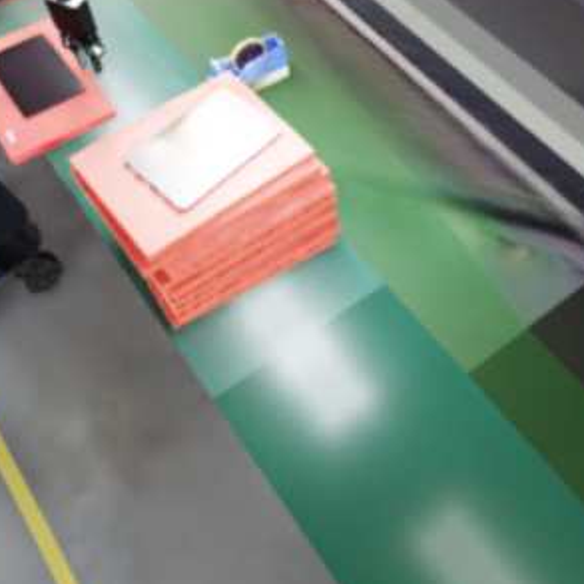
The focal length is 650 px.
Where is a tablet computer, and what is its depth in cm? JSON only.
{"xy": [24, 60], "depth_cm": 166.9}
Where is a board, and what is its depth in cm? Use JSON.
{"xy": [190, 295], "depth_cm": 123.5}
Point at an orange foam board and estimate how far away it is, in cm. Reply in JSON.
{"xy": [8, 132], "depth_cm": 156.2}
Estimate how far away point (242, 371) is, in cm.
128.2
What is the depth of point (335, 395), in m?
1.26
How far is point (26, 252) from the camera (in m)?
2.14
